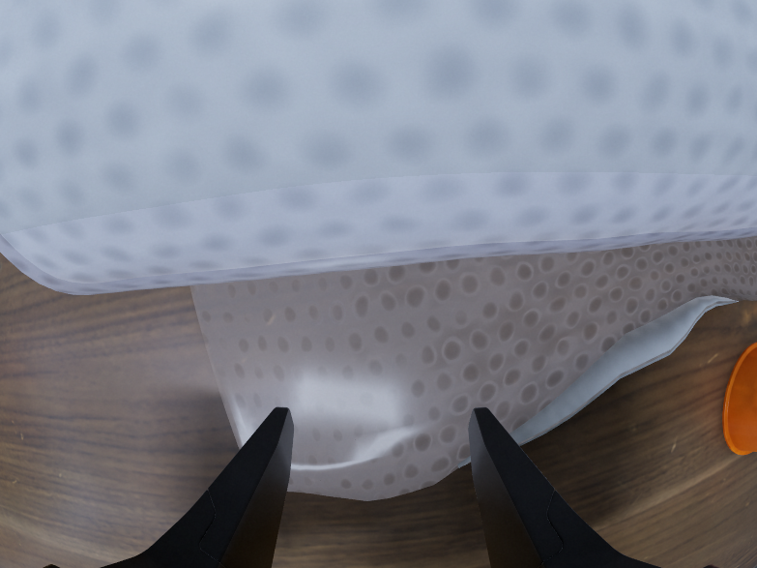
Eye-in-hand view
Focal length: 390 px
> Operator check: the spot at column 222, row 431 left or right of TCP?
left
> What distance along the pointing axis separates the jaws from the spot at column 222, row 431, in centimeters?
1.4
